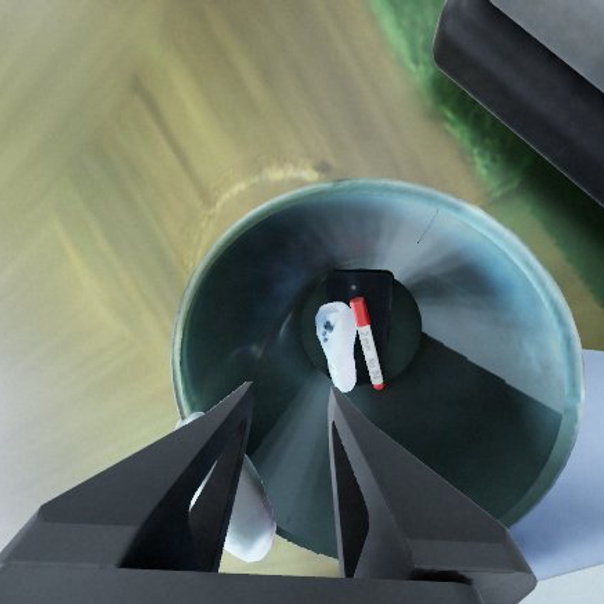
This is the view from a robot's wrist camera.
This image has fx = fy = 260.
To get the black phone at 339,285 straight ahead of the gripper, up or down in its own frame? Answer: For pointing at the black phone at 339,285, the required vertical shift in the gripper's own frame is down.
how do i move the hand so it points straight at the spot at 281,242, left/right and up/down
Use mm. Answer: That's 13 mm to the left and 50 mm up.
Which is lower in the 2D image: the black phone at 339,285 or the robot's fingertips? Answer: In the 2D image, the robot's fingertips appear lower than the black phone at 339,285.
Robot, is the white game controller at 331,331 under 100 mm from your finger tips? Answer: No.
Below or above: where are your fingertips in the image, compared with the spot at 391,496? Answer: In the image, the fingertips are above the spot at 391,496.
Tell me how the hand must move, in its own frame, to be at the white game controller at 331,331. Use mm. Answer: Measured from the fingertips in the gripper's frame, the white game controller at 331,331 lies 37 mm to the right, 66 mm down and 191 mm forward.
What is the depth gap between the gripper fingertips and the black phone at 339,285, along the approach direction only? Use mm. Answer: Looks like 244 mm.
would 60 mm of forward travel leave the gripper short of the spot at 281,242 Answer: Yes.
